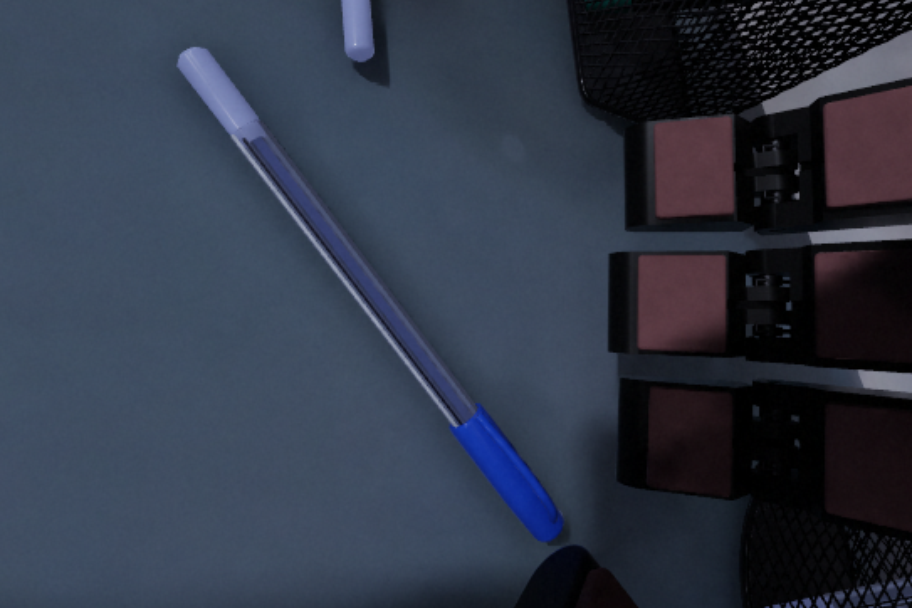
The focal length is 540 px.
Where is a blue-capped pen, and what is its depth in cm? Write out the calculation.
Pixel: (378, 298)
Edge pixels: (185, 50), (469, 419)
Span in the image = √((469 - 185)² + (419 - 50)²) = 466 px
True span ≈ 10.0 cm
Distance = focal length × true span / span in the image = 540 × 10.0 / 466 = 11.6 cm
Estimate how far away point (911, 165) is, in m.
0.109
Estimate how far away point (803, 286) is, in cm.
12.8
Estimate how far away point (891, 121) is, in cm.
11.2
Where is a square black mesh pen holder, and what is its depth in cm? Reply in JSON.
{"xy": [645, 59], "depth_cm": 22.6}
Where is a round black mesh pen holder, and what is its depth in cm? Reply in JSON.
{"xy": [807, 550], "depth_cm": 21.4}
